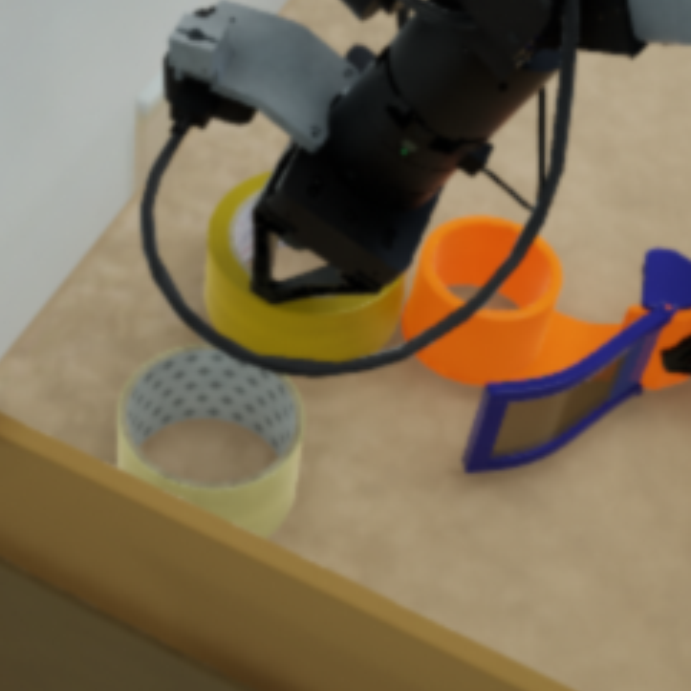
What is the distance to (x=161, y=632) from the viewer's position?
59.3 cm

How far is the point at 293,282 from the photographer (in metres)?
0.789

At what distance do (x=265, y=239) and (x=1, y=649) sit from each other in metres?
0.222

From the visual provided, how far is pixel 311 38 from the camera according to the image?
74.0 centimetres

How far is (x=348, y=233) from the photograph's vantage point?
0.711 meters

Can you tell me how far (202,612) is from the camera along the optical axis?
56.9 cm

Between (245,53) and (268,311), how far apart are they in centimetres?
14.9

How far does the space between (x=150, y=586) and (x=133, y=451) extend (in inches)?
7.29

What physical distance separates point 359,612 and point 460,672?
36 millimetres

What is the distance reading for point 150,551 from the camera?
1.827 feet

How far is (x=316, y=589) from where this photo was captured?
1.724ft

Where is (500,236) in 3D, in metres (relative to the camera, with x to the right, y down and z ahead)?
(0.079, -0.055, 0.874)

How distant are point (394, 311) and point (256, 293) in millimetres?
89

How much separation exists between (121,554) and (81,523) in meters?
0.017

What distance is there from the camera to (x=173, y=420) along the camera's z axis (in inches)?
32.64

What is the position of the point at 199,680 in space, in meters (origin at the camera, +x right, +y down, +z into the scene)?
(-0.051, 0.116, 0.585)

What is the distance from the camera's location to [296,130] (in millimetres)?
712

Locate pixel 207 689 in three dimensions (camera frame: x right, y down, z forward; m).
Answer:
(-0.048, 0.119, 0.586)
